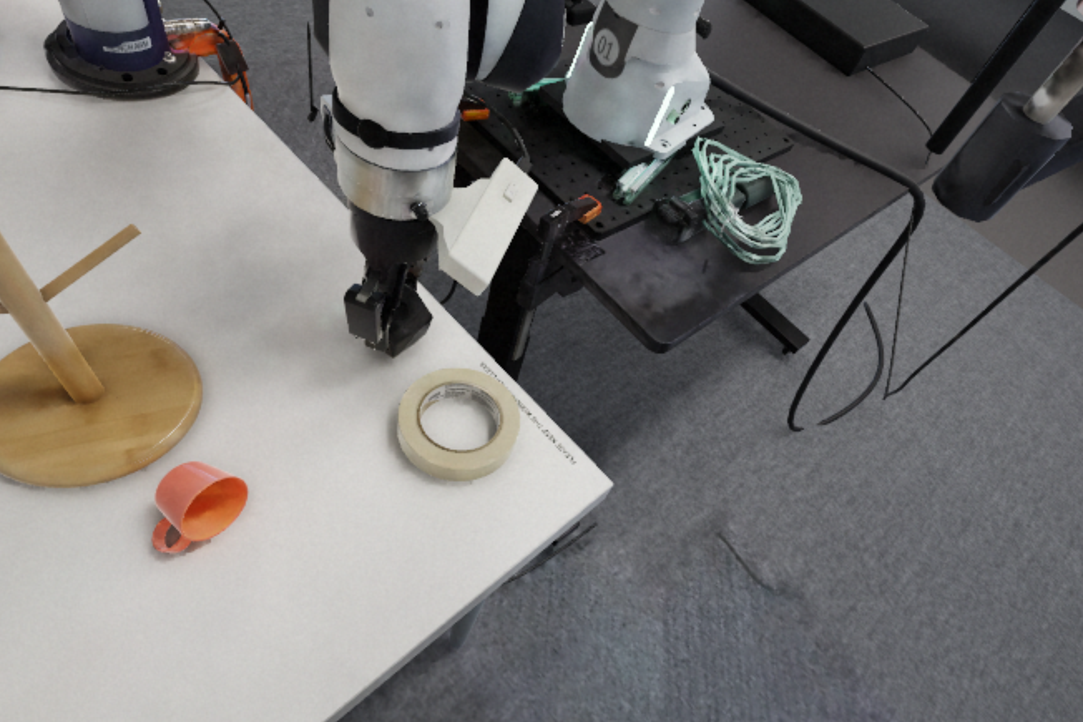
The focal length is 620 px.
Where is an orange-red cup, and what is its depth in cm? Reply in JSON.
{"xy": [211, 493], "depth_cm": 52.3}
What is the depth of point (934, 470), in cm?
177.3
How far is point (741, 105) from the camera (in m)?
1.01
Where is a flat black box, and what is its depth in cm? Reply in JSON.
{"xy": [847, 7], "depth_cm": 124.8}
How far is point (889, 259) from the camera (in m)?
1.16
